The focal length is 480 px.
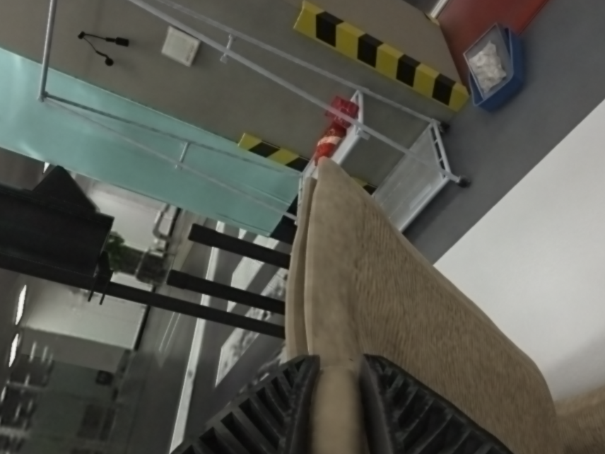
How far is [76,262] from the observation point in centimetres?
183.1

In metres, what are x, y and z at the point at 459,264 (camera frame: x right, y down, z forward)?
(0.155, 0.037, 0.471)

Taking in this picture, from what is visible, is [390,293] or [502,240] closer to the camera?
[390,293]

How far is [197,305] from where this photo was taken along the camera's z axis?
1910mm

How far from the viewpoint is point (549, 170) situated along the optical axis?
39.9 cm

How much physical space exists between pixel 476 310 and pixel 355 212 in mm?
96

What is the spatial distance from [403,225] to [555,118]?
72.7cm

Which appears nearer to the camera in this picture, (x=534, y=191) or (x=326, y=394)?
(x=326, y=394)

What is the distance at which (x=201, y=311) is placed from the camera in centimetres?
190.1

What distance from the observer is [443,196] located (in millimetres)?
1978

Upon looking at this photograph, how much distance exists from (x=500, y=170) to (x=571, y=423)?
1.53 meters

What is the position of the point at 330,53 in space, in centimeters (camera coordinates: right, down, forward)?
(11.4, -69.3, 192.8)

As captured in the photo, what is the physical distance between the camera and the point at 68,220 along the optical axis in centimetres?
177.8

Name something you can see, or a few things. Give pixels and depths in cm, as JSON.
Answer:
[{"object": "rack", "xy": [411, 204], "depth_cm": 203.0}, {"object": "blue bin", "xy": [516, 77], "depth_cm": 169.2}]

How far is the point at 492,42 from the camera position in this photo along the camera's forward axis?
1.81m

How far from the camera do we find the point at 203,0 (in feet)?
5.91

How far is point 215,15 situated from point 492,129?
1135 mm

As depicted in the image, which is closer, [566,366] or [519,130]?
[566,366]
